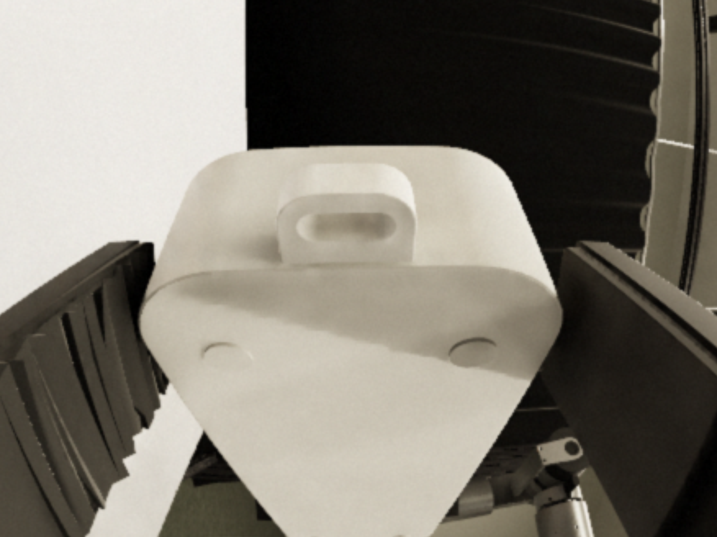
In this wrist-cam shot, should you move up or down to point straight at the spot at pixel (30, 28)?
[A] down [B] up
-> [B]
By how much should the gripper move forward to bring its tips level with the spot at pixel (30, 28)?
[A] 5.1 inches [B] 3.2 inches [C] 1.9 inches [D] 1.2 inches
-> [A]
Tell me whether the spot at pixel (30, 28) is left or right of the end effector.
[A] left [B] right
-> [A]
